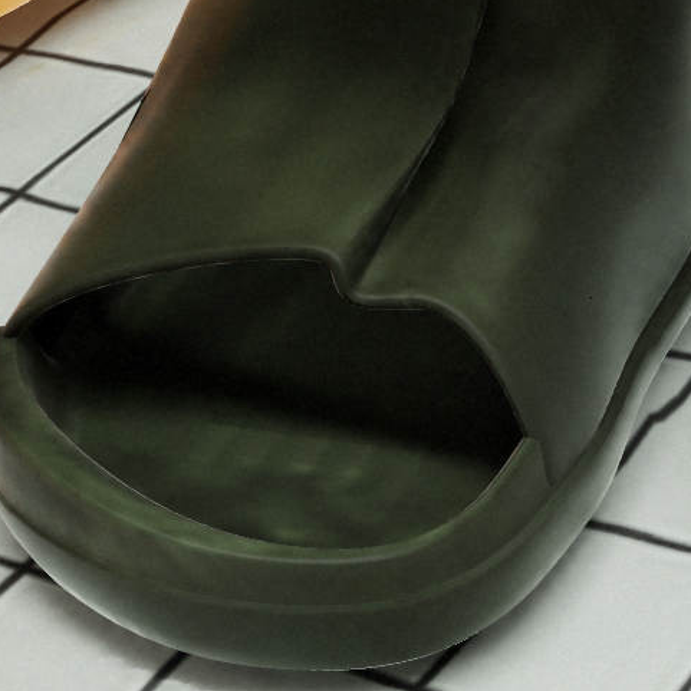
Work out how far the dark green slide sandal at (509,210) is from the camera's viewpoint. Round it. ~22 inches
What is the Euclidean distance between the point at (114,513) and the dark green slide sandal at (509,210)? Round it. ~3 inches
Could you estimate how far the point at (612,277) is from the camera? Round it. ~22 inches
quick q: the point at (249,144) under 48 inches from the cam? Write 1 for yes and 0 for no. 1
Please tell me whether the point at (114,513) or the point at (209,273) is farther from the camera. The point at (209,273)
Say the depth of the point at (515,52). Round it. ~23 inches
depth of the point at (474,270)
Round it. ~21 inches
